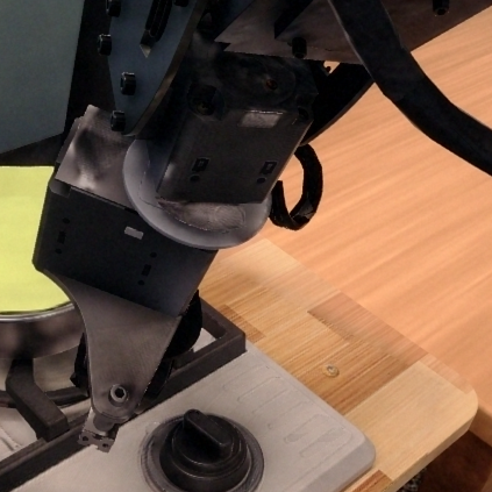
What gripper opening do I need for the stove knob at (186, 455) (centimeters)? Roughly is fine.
3
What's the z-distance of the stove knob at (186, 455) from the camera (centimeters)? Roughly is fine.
30
